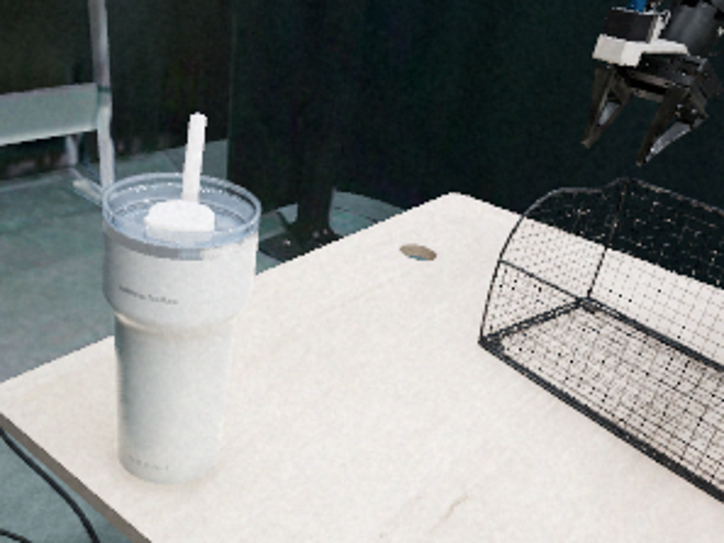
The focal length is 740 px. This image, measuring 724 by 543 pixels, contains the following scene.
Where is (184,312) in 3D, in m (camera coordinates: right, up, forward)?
(-0.109, -0.026, 0.440)

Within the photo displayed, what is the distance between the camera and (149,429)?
1.611ft

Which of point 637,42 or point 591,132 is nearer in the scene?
point 637,42

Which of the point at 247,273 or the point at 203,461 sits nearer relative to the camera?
the point at 247,273

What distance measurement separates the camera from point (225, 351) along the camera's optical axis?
49.1cm

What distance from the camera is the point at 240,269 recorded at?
0.453 m

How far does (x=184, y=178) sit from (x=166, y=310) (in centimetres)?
9.8

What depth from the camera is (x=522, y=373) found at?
0.732 metres

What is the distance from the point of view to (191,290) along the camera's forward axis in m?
0.435

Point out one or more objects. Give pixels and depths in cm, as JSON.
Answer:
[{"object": "drinking straw", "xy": [198, 122], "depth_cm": 49.0}, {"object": "tumbler", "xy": [179, 351], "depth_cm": 46.2}]

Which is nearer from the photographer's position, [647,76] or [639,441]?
[639,441]

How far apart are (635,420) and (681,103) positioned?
11.78 inches

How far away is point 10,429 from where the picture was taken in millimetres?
548

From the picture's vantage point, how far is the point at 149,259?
0.423 m

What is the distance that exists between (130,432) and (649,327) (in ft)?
1.961

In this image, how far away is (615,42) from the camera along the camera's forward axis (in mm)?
685

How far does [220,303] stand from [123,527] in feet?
0.580

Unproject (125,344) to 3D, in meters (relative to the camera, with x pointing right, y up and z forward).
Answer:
(-0.156, -0.048, 0.469)
